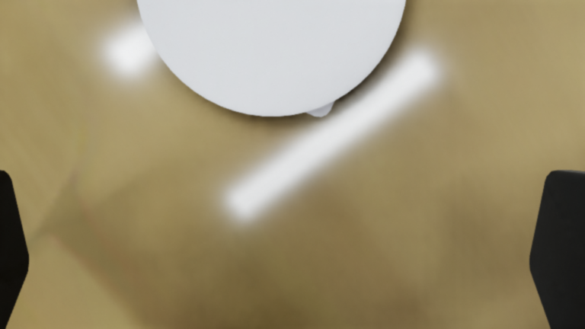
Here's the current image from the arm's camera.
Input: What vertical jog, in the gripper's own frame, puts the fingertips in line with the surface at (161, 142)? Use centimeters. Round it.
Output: Down: 1cm.
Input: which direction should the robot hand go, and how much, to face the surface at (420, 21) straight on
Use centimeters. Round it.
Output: Right: 3cm, then up: 1cm.
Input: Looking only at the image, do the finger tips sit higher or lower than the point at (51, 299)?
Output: Higher.
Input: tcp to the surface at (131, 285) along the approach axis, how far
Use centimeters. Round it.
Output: 4cm.
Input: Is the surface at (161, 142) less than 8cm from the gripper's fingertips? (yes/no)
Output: Yes.
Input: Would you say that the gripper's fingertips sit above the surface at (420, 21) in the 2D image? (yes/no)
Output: No.
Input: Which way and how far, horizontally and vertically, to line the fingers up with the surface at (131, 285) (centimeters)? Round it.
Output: Left: 4cm, then down: 4cm.
